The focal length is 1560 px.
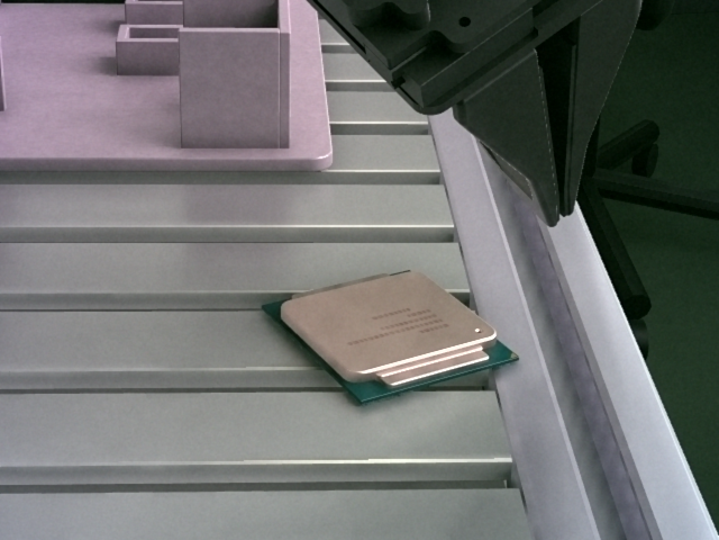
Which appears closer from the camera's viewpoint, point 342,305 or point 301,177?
point 342,305

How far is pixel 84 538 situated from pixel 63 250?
0.13m

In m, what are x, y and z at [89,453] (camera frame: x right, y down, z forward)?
(-0.060, 0.041, 0.345)

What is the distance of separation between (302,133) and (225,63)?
0.128 ft

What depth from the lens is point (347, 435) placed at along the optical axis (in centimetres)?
35.4

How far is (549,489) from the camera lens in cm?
33.7

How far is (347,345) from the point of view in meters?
0.38

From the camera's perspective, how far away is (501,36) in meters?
0.32

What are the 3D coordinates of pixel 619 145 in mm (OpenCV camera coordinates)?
(385, -184, 2313)

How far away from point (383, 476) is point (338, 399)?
0.03m

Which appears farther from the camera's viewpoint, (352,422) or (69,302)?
(69,302)

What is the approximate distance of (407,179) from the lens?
0.49m

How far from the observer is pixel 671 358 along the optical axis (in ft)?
6.51

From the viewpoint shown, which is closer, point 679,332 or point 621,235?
point 679,332

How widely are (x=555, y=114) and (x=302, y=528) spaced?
0.371 ft

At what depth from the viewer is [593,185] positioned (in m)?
2.16

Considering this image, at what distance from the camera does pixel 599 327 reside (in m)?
0.40
